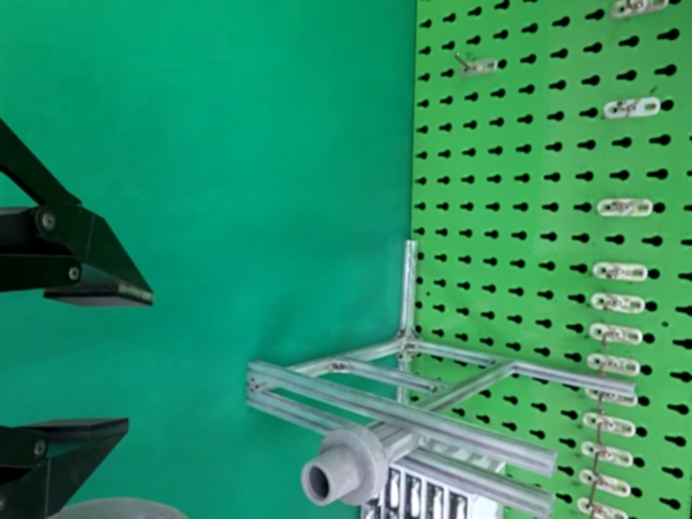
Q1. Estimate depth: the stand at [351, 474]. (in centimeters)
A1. approximately 42.4 cm

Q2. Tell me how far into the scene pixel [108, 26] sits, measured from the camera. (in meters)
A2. approximately 0.492 m

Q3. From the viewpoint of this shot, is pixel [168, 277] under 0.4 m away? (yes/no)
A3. no

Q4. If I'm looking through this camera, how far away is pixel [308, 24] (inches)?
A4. approximately 28.3 in

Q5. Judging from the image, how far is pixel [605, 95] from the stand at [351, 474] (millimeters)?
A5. approximately 689 mm

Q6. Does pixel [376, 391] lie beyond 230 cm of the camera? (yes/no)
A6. no

